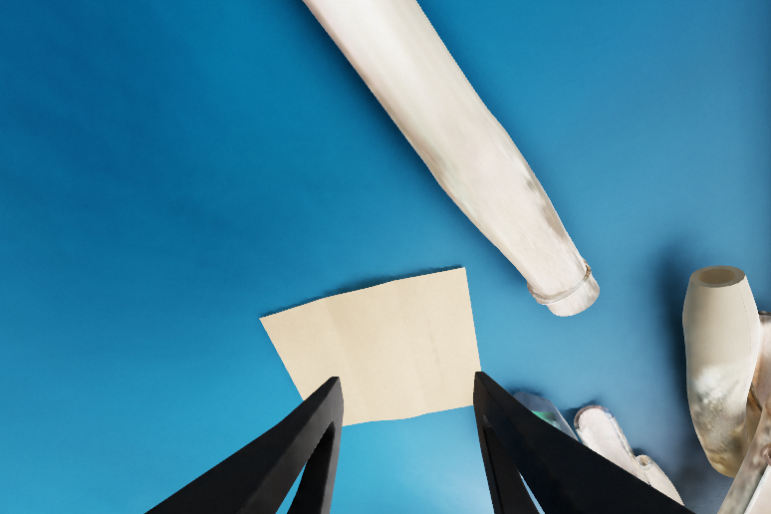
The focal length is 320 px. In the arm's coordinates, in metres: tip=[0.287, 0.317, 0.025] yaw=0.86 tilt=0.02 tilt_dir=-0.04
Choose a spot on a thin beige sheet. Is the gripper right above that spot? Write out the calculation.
Thin beige sheet: at (325, 341)
Where the gripper would land: (405, 320)
Offset right in the image ≈ -0.040 m
Offset up in the image ≈ -0.010 m
Image right, in the arm's axes = (cos(yaw), sin(yaw)) = (cos(0.86), sin(0.86)) = (0.652, 0.758)
Image up, in the arm's axes = (-sin(yaw), cos(yaw)) = (-0.758, 0.652)
Move = offset right × image right + offset up × image up = -0.040 × (0.652, 0.758) + (-0.010) × (-0.758, 0.652) = (-0.019, -0.037) m
Goal = tip + move = (0.287, 0.317) + (-0.019, -0.037) = (0.268, 0.280) m
Distance to move = √((-0.019)² + (-0.037)²) = 0.042 m
Lined up (within 0.02 m)? 0.042 ≥ 0.02, so no
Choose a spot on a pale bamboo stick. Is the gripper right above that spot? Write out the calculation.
Pale bamboo stick: at (508, 190)
Where the gripper would land: (405, 320)
Offset right in the image ≈ 0.034 m
Offset up in the image ≈ 0.063 m
Image right, in the arm's axes = (cos(yaw), sin(yaw)) = (cos(0.86), sin(0.86)) = (0.652, 0.758)
Image up, in the arm's axes = (-sin(yaw), cos(yaw)) = (-0.758, 0.652)
Move = offset right × image right + offset up × image up = 0.034 × (0.652, 0.758) + 0.063 × (-0.758, 0.652) = (-0.026, 0.067) m
Goal = tip + move = (0.287, 0.317) + (-0.026, 0.067) = (0.261, 0.384) m
Distance to move = √((-0.026)² + 0.067²) = 0.072 m
Lined up (within 0.02 m)? 0.072 ≥ 0.02, so no
